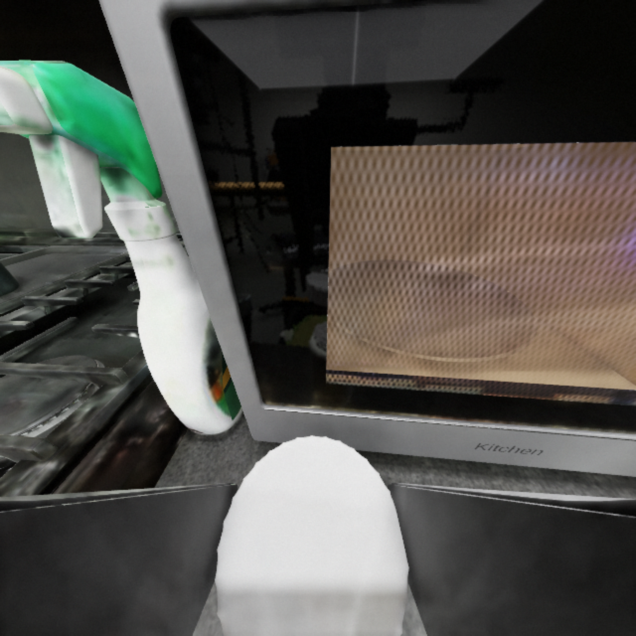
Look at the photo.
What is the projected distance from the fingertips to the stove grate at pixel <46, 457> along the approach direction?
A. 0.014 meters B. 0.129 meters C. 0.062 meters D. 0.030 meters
C
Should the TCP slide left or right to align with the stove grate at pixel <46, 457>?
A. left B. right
A
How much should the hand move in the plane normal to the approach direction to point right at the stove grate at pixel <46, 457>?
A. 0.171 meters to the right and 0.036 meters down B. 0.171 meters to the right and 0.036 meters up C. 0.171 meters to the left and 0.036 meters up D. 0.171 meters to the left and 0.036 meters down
D
